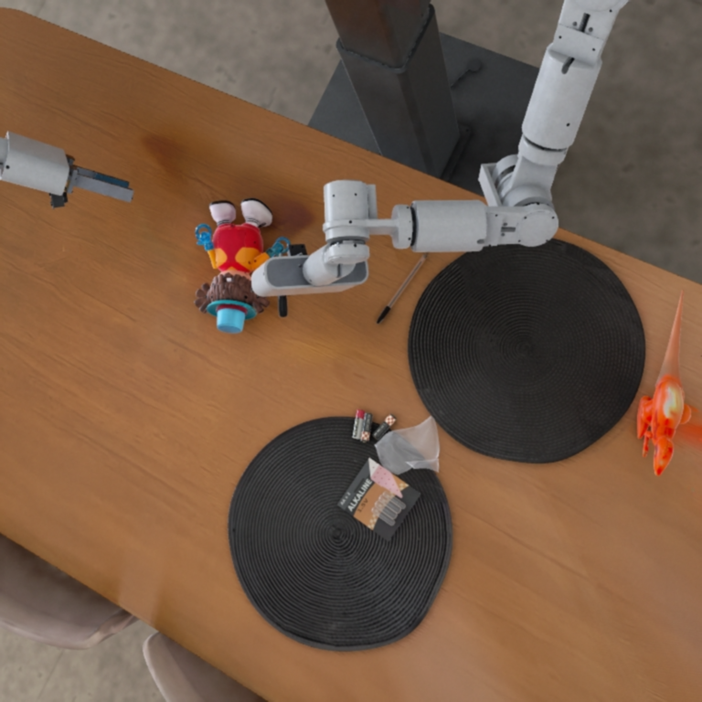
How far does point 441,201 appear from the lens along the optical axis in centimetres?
134.9

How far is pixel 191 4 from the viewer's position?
2.81 m

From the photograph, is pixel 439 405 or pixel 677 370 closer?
pixel 677 370

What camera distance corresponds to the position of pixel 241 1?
2.79 m

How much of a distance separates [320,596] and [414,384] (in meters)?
0.39

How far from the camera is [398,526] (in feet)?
5.44

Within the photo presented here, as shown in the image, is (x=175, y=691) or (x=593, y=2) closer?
(x=593, y=2)

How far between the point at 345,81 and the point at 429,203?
1128 millimetres

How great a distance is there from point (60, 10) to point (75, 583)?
175.4cm

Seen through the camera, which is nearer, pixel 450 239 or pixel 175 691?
pixel 450 239

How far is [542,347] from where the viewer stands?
166.7 centimetres

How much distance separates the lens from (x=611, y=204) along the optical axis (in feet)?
8.18

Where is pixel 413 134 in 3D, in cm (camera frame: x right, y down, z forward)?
(12.7, -43.8, 199.4)

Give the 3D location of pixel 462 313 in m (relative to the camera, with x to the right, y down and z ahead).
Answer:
(0.194, -0.064, 1.703)

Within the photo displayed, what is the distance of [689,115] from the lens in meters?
2.50

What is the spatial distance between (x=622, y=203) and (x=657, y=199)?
87 mm

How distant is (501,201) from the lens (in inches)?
55.53
